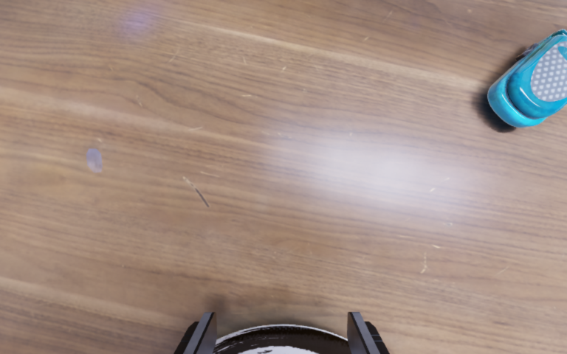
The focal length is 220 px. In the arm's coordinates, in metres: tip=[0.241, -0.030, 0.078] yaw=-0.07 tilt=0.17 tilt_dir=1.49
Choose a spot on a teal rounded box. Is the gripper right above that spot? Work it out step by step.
Teal rounded box: at (540, 66)
Where the gripper would land: (282, 285)
Offset right in the image ~ 0.221 m
Offset up in the image ~ 0.194 m
Image right, in the arm's axes = (cos(yaw), sin(yaw)) = (cos(-0.07), sin(-0.07)) = (0.998, -0.070)
Image up, in the arm's axes = (-sin(yaw), cos(yaw)) = (0.070, 0.998)
Move = offset right * image right + offset up * image up = 0.221 * (0.998, -0.070) + 0.194 * (0.070, 0.998) = (0.234, 0.178) m
Goal = tip + move = (0.241, -0.030) + (0.234, 0.178) = (0.475, 0.148) m
Distance to move = sqrt(0.234**2 + 0.178**2) = 0.294 m
Lined up (within 0.02 m)? 0.294 >= 0.02, so no
